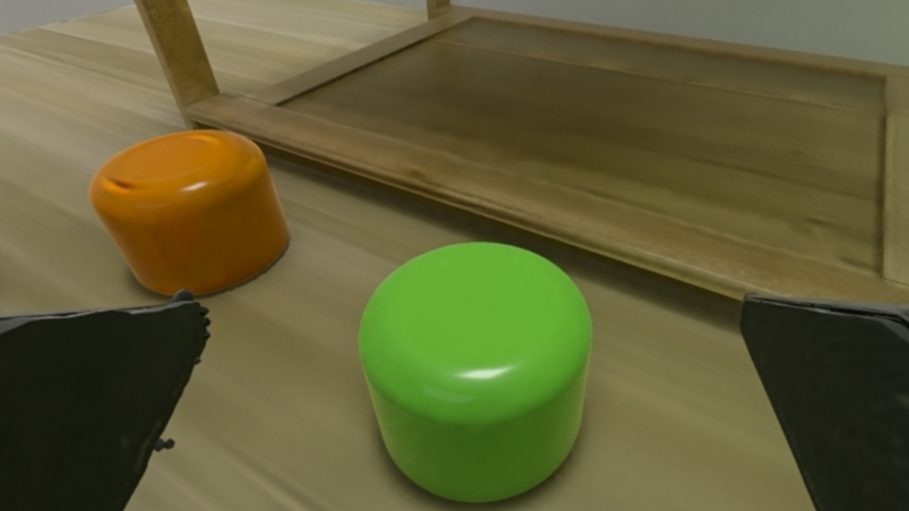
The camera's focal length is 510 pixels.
gripper to the green cylinder near [503, 476] move?? left right up down fwd back
A) 0 inches to the right, 2 inches up, 1 inch forward
B) 0 inches to the right, 2 inches down, 1 inch forward
B)
What distance is the orange cylinder near [167, 261] from the camera at?
A) 6 inches
B) 3 inches
C) 2 inches
A)
Please estimate how far the surface at [903, 89] lies ahead of the gripper tips along its pointing axis.
A) 4 inches
B) 7 inches
B)
Is the orange cylinder near [167, 261] on the gripper's right or left side?
A) left
B) right
A)
Is moving up or moving down in the wrist cam view what aims the gripper at the surface at [903, 89]?
A) down
B) up
B)
Sideways move to line up with the surface at [903, 89], please.
A) 8 inches to the right
B) 8 inches to the left
A)
